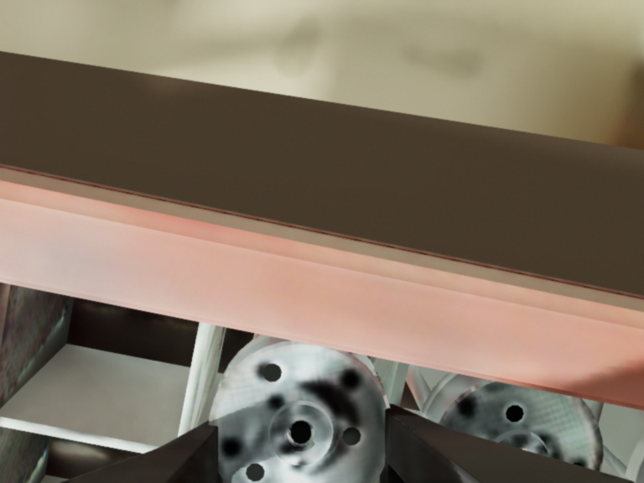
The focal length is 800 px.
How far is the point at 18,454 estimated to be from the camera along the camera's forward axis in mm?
216

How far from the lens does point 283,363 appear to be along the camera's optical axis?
153mm

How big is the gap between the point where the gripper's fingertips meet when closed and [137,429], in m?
0.052

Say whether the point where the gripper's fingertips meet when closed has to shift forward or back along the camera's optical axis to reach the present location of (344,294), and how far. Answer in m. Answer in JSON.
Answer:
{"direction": "back", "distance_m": 0.037}

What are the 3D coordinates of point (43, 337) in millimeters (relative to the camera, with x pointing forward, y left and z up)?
(218, 77, -27)

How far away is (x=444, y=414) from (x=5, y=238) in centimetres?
9.2

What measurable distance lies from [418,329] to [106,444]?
0.317 ft

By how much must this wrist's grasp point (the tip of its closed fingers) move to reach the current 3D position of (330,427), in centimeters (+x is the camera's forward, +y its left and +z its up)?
(-1.3, -0.6, 0.6)

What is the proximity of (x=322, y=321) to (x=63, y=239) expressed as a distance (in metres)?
0.043

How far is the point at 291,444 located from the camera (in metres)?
0.154

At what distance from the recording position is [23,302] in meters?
0.195

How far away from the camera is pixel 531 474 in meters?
0.097

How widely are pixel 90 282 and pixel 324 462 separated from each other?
0.197ft

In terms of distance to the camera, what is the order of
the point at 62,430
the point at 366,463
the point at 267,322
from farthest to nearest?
the point at 62,430
the point at 366,463
the point at 267,322

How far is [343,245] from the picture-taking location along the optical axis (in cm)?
13.8

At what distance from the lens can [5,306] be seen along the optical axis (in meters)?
0.183

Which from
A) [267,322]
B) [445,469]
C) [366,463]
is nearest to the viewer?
[445,469]

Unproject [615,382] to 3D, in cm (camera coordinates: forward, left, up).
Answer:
(13.3, -4.8, -2.3)

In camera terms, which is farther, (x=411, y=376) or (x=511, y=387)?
(x=411, y=376)

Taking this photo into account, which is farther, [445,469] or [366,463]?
[366,463]

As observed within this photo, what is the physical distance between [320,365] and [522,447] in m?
0.046

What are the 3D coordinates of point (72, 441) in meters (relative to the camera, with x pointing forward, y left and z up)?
(0.252, 0.080, -0.064)

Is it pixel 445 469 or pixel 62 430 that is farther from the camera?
pixel 62 430

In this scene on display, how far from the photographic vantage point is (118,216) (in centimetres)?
12.6

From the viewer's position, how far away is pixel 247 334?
0.250 meters

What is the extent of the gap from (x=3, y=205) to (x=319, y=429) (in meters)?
0.071

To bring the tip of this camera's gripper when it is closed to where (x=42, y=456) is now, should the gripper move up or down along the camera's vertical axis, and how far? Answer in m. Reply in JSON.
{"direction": "down", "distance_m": 0.025}
